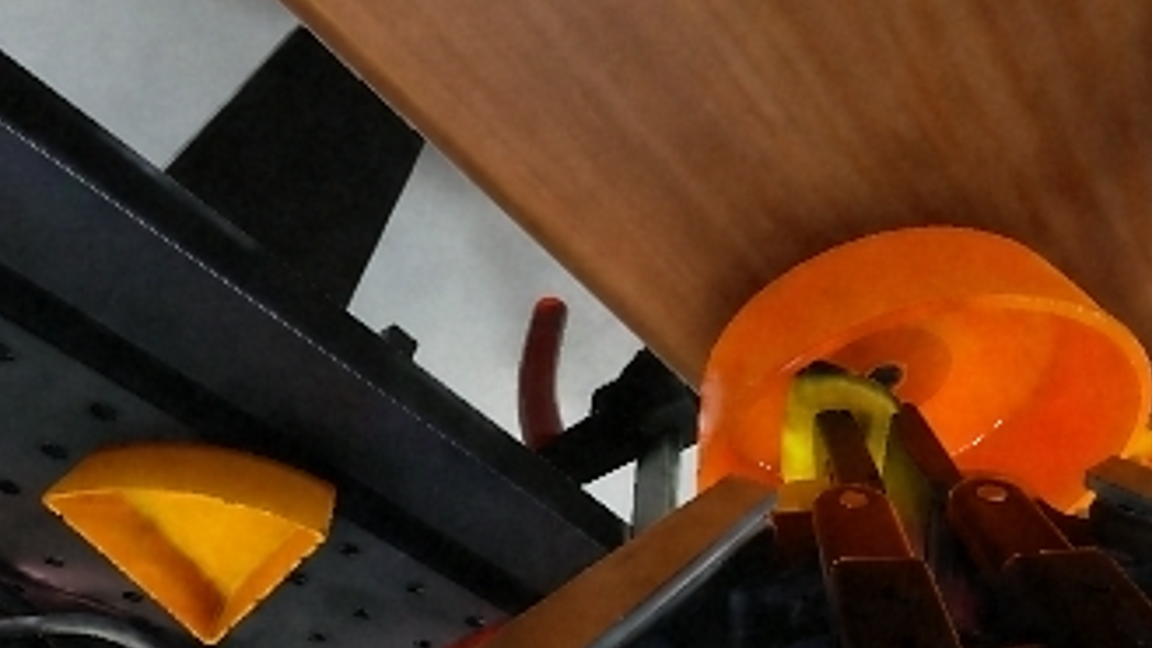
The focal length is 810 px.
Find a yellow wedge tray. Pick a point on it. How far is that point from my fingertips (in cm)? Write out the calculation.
Where the fingertips would meet: at (868, 448), depth ≈ 16.8 cm
Yellow wedge tray: at (236, 516), depth ≈ 22.3 cm
Ahead = object depth − fingertip depth = 22.3 − 16.8 = 5.5 cm
Right of the fingertips ≈ -16.1 cm
Down from the fingertips ≈ 2.9 cm
Straight-line distance = √(ahead² + right² + down²) = √(5.5² + (-16.1)² + 2.9²) = 17.3 cm
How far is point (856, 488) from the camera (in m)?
0.13
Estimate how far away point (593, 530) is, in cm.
26.2
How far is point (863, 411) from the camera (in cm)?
16.0
